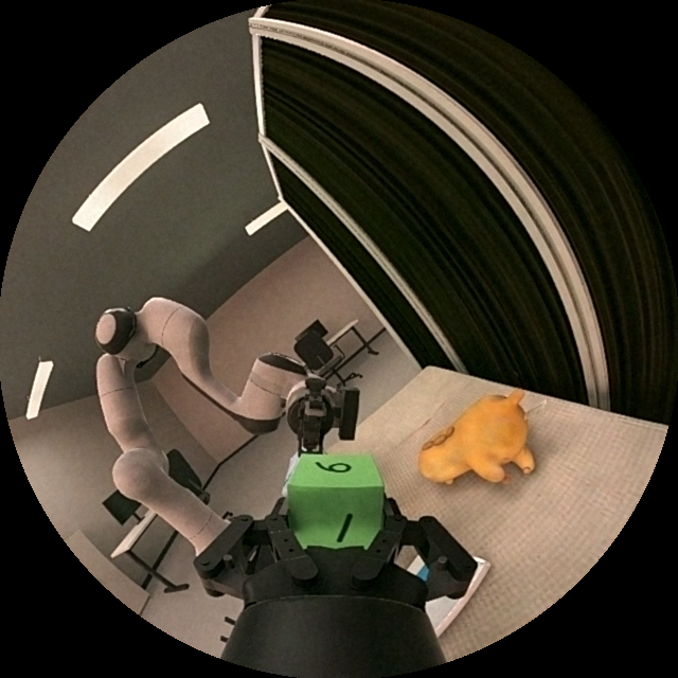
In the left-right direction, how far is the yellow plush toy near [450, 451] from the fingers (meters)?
right by 0.162 meters

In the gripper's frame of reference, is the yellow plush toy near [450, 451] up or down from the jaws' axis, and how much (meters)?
down by 0.013 meters

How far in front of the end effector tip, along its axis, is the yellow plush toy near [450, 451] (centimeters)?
about 13.2 centimeters

